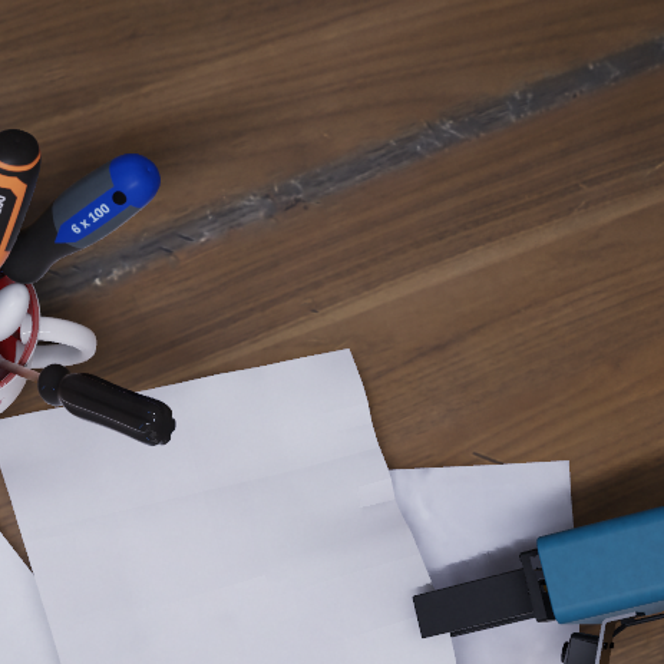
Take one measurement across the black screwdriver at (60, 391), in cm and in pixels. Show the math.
Actual span ≈ 2.0 cm
Edges: (55, 405), (69, 370)
Span in pixels = √((69 − 55)² + (405 − 370)²) = 38 px
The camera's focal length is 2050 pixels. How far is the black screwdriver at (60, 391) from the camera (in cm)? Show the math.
Depth = focal length × actual span / span in pixels = 2050 × 2.0 / 38 = 107.9 cm
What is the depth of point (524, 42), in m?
1.292
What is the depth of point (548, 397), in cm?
123.7
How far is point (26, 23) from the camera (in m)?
1.254
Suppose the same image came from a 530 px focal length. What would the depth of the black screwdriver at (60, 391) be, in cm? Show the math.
Depth = focal length × actual span / span in pixels = 530 × 2.0 / 38 = 27.9 cm
